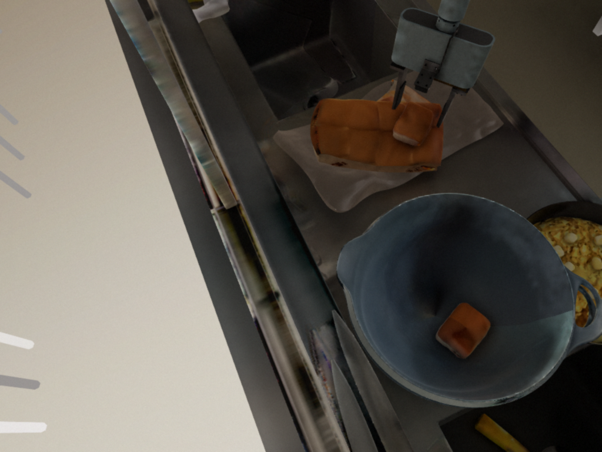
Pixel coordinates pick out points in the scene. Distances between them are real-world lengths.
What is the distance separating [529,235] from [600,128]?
1716mm

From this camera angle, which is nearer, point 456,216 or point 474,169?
point 456,216

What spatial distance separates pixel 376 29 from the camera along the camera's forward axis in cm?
128.3

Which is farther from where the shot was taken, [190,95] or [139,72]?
[139,72]

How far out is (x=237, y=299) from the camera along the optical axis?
0.63 metres

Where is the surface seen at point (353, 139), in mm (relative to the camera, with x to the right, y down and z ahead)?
(111, -182, 919)

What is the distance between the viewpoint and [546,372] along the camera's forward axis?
59.0 cm

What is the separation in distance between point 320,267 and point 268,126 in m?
0.39

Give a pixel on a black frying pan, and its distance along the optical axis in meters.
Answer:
(584, 208), 0.840 meters

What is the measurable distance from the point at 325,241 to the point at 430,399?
0.40 meters

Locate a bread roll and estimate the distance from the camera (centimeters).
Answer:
[415, 122], 87.2 centimeters

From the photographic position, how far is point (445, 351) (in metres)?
0.79

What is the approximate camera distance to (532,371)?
62.6 cm

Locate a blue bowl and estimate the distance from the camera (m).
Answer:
(465, 246), 0.805 m

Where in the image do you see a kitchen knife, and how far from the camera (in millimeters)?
(368,385), 554 millimeters

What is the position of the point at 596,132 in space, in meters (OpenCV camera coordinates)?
(1.352, -0.429, 1.989)

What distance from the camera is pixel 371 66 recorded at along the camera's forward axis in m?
1.43

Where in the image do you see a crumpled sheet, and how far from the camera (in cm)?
(337, 190), 90.0 cm

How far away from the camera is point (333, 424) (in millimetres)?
529

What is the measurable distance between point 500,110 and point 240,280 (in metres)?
0.77

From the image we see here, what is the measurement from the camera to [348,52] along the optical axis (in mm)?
1542

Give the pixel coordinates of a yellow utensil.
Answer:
(513, 446)
